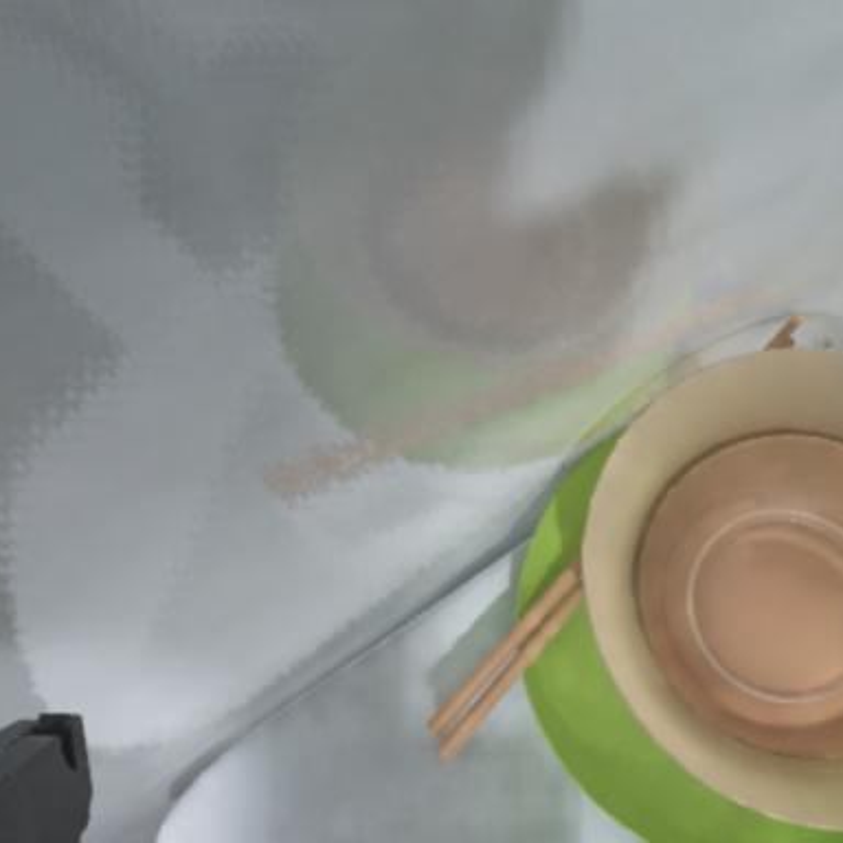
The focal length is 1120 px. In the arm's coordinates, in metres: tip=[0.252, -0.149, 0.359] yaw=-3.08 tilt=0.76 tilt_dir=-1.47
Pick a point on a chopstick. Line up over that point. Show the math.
Chopstick: pixel (448, 707)
Where the gripper would land: (563, 769)
Offset right in the image ≈ -0.046 m
Offset up in the image ≈ 0.022 m
Image right, in the arm's axes = (cos(yaw), sin(yaw)) = (cos(-3.08), sin(-3.08)) = (-0.998, -0.062)
Image up, in the arm's axes = (-sin(yaw), cos(yaw)) = (0.062, -0.998)
Move = offset right · image right + offset up · image up = -0.046 · (-0.998, -0.062) + 0.022 · (0.062, -0.998) = (0.047, -0.019) m
New position = tip + move = (0.252, -0.149) + (0.047, -0.019) = (0.299, -0.168) m
Length of the move = √(0.047² + (-0.019)²) = 0.051 m
Lined up already (within 0.02 m)? 0.051 ≥ 0.02, so no
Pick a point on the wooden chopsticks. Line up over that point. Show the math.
Wooden chopsticks: pixel (549, 624)
Where the gripper would land: (563, 769)
Offset right in the image ≈ -0.007 m
Offset up in the image ≈ 0.057 m
Image right, in the arm's axes = (cos(yaw), sin(yaw)) = (cos(-3.08), sin(-3.08)) = (-0.998, -0.062)
Image up, in the arm's axes = (-sin(yaw), cos(yaw)) = (0.062, -0.998)
Move = offset right · image right + offset up · image up = -0.007 · (-0.998, -0.062) + 0.057 · (0.062, -0.998) = (0.011, -0.056) m
New position = tip + move = (0.252, -0.149) + (0.011, -0.056) = (0.263, -0.205) m
Length of the move = √(0.011² + (-0.056)²) = 0.057 m
Lined up already (within 0.02 m)? 0.057 ≥ 0.02, so no
